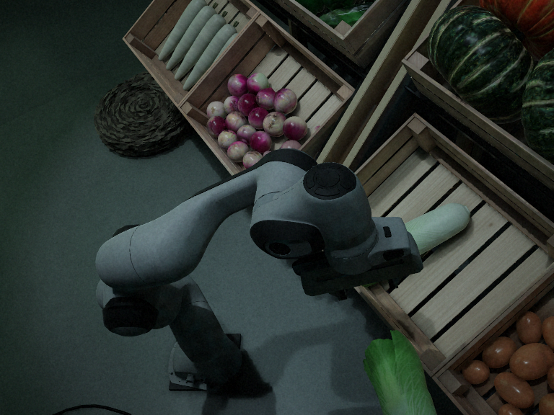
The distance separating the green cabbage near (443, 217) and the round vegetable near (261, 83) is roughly 663 millimeters.
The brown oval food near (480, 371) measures 52 millimeters across.
